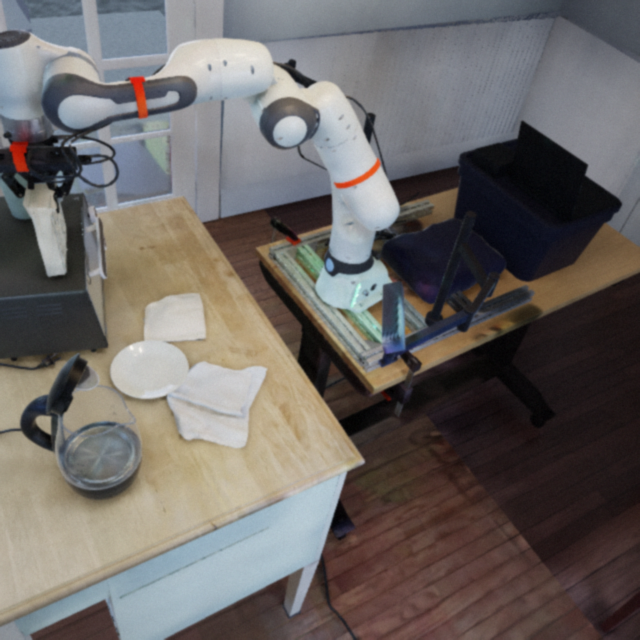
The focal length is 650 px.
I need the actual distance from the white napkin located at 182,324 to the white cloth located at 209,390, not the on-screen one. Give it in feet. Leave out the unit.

0.7

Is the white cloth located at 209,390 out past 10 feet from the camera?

no

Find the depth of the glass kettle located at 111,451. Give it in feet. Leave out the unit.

3.8

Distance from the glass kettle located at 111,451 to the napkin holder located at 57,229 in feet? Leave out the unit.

1.5

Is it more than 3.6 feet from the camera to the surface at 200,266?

yes

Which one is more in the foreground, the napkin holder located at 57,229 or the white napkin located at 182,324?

napkin holder

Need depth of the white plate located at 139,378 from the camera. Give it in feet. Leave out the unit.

4.8

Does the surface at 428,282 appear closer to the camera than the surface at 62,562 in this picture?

no

